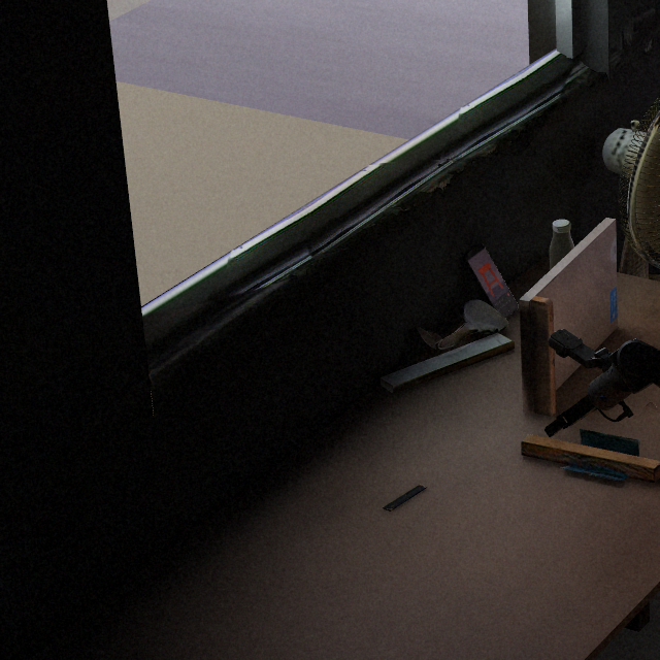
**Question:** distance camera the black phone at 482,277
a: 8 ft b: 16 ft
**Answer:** b

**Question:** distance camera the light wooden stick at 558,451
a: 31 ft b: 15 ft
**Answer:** b

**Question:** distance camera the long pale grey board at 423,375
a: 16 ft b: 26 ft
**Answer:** a

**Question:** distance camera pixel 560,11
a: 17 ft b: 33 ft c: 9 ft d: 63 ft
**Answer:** a

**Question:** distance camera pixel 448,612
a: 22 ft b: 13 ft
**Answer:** b

